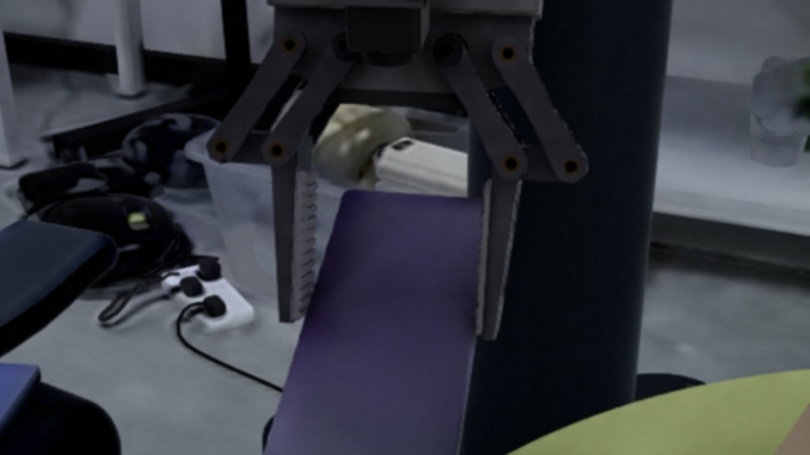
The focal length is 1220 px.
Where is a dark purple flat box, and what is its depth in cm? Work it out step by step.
Position in the image: (395, 434)
Edges: (300, 330), (473, 356)
Span in the image = sqrt((473 - 300)^2 + (356 - 330)^2) = 175 px
Actual span ≈ 6.3 cm
Depth = focal length * actual span / span in the image = 1220 * 6.3 / 175 = 43.9 cm
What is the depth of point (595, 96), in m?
0.90
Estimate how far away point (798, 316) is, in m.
2.05
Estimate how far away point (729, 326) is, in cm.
202.7
